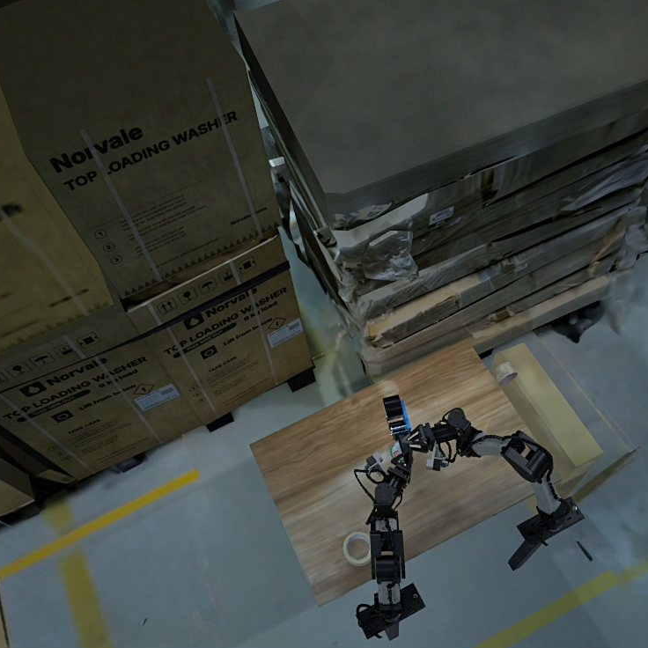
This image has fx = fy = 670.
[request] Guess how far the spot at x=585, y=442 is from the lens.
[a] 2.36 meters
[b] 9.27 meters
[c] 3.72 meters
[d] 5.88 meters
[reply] a
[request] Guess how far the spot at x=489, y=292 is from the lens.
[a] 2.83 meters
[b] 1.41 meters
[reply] a
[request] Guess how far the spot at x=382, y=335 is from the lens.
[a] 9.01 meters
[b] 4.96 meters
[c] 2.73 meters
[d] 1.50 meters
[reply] c
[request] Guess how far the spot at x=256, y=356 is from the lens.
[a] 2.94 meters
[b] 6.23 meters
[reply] a
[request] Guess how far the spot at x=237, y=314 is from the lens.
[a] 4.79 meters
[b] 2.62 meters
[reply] b
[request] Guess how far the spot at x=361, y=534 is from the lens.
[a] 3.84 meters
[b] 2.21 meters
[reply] b
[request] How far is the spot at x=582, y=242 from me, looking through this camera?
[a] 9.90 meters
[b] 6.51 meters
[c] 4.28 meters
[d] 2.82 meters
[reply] d
